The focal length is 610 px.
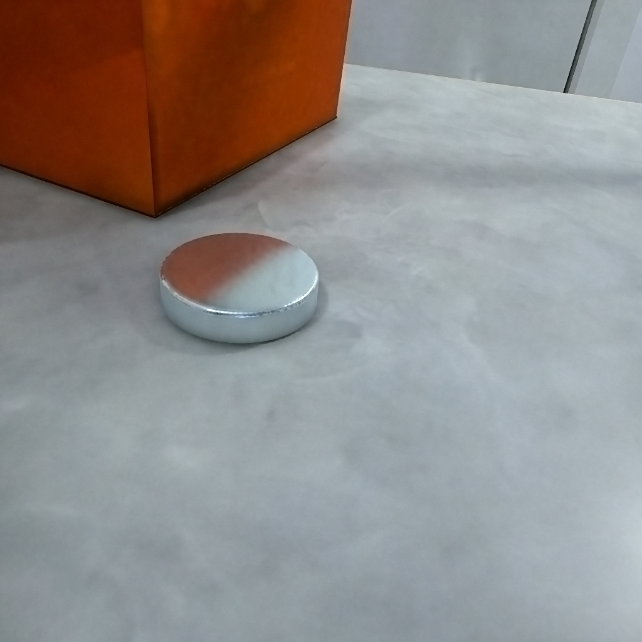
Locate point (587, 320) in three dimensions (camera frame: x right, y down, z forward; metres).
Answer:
(0.114, 0.000, 0.261)

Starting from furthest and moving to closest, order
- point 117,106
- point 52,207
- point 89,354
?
1. point 52,207
2. point 117,106
3. point 89,354

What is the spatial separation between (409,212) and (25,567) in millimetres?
251

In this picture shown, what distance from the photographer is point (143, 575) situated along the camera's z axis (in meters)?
0.150

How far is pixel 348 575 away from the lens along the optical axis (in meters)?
0.155

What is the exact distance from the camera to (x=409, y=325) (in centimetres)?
24.6

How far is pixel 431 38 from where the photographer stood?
1807 mm

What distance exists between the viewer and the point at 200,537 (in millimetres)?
160

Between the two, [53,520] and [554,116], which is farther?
[554,116]

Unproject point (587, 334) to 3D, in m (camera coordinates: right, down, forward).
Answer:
(0.111, 0.006, 0.253)

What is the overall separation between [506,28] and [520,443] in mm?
1851

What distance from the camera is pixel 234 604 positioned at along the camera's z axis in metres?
0.146

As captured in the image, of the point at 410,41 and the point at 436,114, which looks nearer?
the point at 436,114

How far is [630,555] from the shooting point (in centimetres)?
16.7

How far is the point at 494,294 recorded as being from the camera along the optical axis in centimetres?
27.2

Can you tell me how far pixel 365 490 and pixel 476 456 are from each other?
3.9 cm

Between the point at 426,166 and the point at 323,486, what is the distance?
0.271 metres
